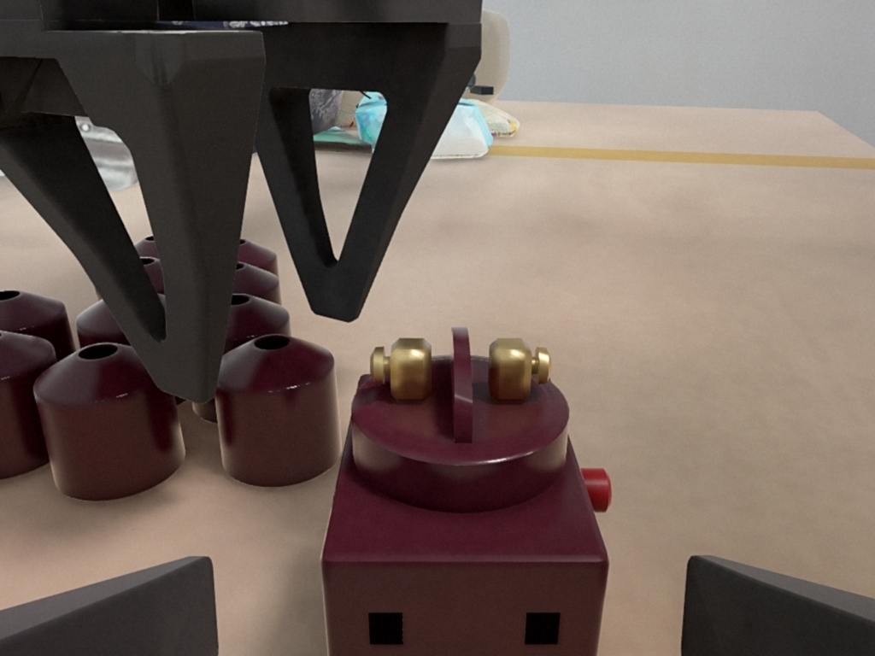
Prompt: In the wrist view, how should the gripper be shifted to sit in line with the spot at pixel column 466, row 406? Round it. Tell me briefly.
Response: It needs 0cm right and 2cm up.

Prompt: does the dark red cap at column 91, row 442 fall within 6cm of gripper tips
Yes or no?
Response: No

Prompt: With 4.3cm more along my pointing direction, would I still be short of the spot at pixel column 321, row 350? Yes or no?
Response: Yes

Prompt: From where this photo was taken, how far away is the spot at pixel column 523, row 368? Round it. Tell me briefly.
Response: The depth is 9cm.

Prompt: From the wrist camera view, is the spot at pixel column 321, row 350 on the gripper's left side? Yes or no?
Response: Yes

